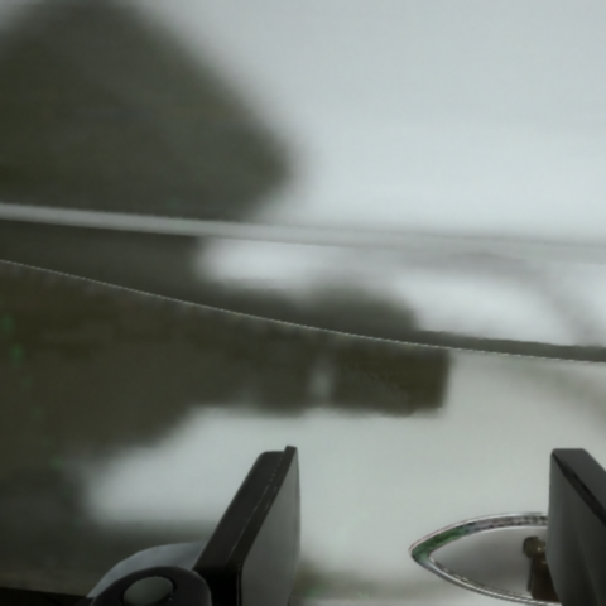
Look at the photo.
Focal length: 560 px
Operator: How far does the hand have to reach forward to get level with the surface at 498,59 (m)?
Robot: About 0.053 m along the axis.
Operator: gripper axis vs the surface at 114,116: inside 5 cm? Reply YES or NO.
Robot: NO
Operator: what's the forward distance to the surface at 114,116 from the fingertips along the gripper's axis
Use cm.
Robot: About 5.4 cm along the axis.
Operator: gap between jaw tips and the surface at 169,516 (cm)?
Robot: Something like 11.7 cm.
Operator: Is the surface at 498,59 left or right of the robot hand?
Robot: The surface at 498,59? right.
